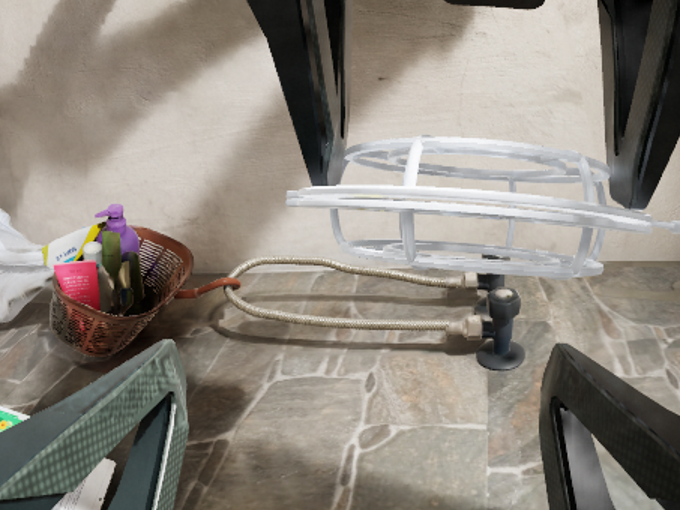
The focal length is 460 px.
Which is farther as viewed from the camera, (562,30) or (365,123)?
(365,123)

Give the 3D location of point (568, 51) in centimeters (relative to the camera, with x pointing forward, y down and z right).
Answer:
(45.0, -23.7, 25.5)

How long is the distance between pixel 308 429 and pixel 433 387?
122 mm

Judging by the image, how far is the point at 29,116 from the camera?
0.659 metres

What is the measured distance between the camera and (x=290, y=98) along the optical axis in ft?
0.286

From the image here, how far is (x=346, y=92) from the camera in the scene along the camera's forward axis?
10.8 cm

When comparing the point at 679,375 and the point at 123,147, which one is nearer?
the point at 679,375

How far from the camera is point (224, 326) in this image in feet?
1.874

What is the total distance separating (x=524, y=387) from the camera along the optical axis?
1.279 ft

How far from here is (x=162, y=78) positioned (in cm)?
58.2

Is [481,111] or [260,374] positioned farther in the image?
[481,111]

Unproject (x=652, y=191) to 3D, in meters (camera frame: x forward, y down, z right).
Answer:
(0.082, -0.015, 0.066)

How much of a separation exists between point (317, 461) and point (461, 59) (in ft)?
1.465

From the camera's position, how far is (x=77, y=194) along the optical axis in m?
0.715

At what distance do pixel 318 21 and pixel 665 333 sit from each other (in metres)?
0.499

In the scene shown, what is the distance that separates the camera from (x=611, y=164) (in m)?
0.094

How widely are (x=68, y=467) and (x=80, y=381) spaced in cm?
55.4
